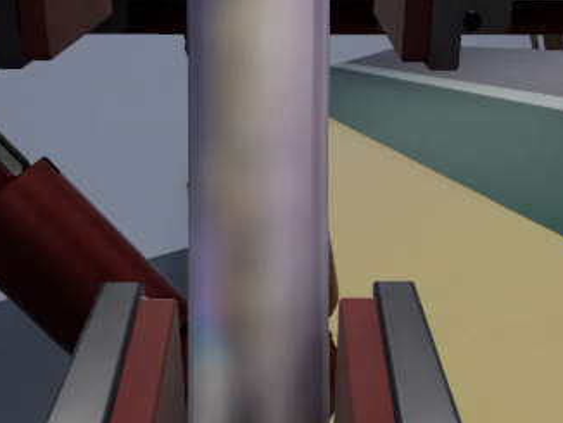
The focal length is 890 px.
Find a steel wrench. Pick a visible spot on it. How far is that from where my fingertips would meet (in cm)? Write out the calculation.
Where the fingertips would meet: at (260, 398), depth ≈ 8.2 cm
Steel wrench: at (270, 121), depth ≈ 8.3 cm
Forward = object depth - fingertip depth = 8.3 - 8.2 = 0.1 cm
Right of the fingertips ≈ 0.1 cm
Down from the fingertips ≈ -2.6 cm
Distance = sqrt(forward^2 + right^2 + down^2) = sqrt(0.1^2 + 0.1^2 + (-2.6)^2) = 2.6 cm
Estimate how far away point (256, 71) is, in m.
0.084
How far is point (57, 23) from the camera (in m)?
0.109
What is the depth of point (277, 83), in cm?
8.3
